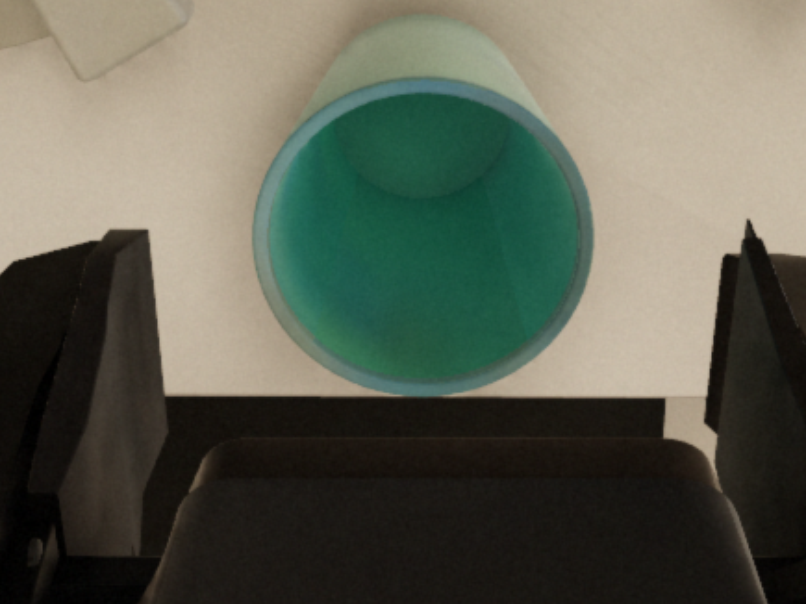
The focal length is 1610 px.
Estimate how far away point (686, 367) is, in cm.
25.4
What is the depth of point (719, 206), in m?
0.24
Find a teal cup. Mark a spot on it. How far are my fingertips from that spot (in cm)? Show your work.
Where the fingertips would meet: at (435, 315), depth ≈ 15.3 cm
Teal cup: at (360, 238), depth ≈ 22.4 cm
Forward = object depth − fingertip depth = 22.4 − 15.3 = 7.1 cm
Right of the fingertips ≈ -0.9 cm
Down from the fingertips ≈ -0.6 cm
Straight-line distance = √(forward² + right² + down²) = √(7.1² + (-0.9)² + (-0.6)²) = 7.2 cm
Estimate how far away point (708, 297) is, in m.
0.25
